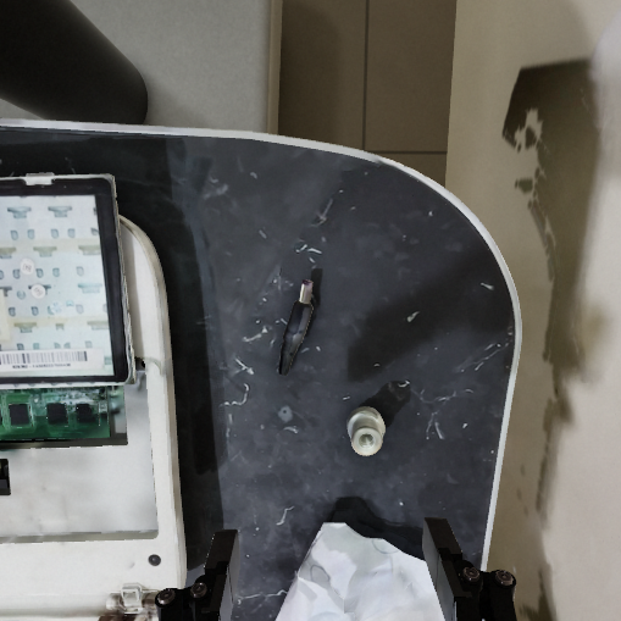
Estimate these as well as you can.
I want to know how far the small stepped cylinder @ (366,428) is from the camera. Give it in inches. Roughly is fine. -> About 8 inches.
In this picture, how far from the camera is the surface at (256,277) (inches)? Roughly is fine. -> About 9 inches.
Of the surface at (208,214) and the surface at (453,7), is the latter farther from the camera? -> Yes.
How far is the surface at (267,311) from me, looking through this camera (inches)? Roughly is fine. -> About 9 inches.
What's the z-distance of the surface at (99,226) from the camera (inches)? Roughly is fine. -> About 8 inches.
What depth would a depth sensor at the camera report for the surface at (209,502) (inches)? Roughly is fine. -> About 10 inches.
